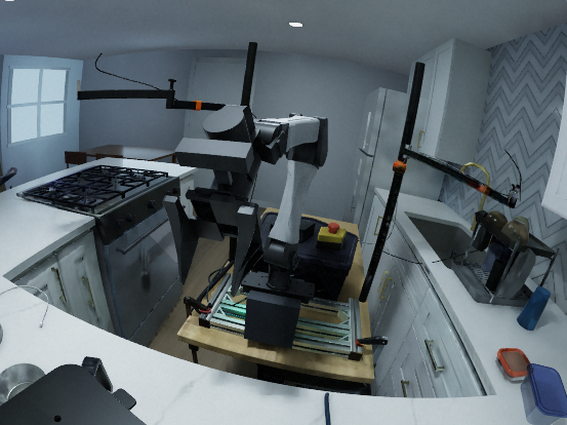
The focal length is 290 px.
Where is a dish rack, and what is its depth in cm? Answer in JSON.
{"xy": [470, 276], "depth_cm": 95.1}
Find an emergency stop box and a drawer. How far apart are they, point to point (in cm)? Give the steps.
Emergency stop box: at (330, 233), depth ≈ 100.3 cm
Drawer: at (413, 364), depth ≈ 94.7 cm
Gap across the image ≈ 60.7 cm
Depth gap = 100.3 − 94.7 = 5.6 cm
Distance = √(gap across the image² + depth gap²) = √(60.7² + 5.6²) = 61.0 cm
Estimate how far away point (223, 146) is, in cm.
31.0
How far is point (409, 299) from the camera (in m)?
1.160
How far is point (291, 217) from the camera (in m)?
0.676
